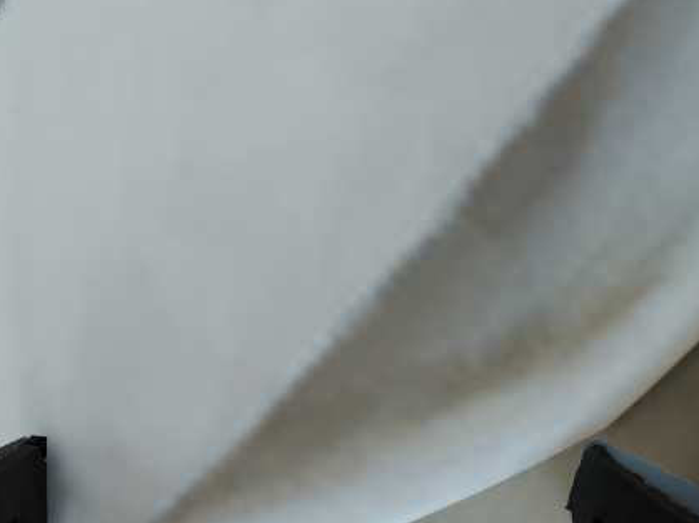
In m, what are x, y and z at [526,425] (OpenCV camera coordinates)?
(0.047, 0.044, 0.152)

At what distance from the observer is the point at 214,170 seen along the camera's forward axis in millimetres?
69

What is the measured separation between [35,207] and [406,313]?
89mm

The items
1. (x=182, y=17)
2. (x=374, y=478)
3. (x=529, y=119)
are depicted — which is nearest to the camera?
(x=529, y=119)

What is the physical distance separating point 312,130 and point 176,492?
4.4 cm

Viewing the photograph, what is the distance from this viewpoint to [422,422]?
0.302 ft

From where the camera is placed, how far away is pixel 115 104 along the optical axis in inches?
3.64

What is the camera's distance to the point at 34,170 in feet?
0.382

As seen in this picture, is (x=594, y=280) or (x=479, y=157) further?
(x=594, y=280)

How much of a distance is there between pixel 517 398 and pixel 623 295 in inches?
1.19

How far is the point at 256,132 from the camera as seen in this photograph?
2.57 inches

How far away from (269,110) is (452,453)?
0.090m

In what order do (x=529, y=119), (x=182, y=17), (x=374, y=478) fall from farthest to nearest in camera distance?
(x=374, y=478), (x=182, y=17), (x=529, y=119)

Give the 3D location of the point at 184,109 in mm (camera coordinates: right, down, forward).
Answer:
(-22, -20, 77)

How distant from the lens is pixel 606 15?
4.1 centimetres

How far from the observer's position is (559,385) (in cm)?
13.5

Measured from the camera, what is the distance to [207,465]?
0.063m

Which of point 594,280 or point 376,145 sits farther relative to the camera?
point 594,280

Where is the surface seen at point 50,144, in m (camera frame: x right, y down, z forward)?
(-0.061, -0.023, 0.112)

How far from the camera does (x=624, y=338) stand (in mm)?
142

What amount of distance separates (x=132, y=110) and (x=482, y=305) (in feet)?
0.196

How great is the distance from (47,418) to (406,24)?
0.281ft
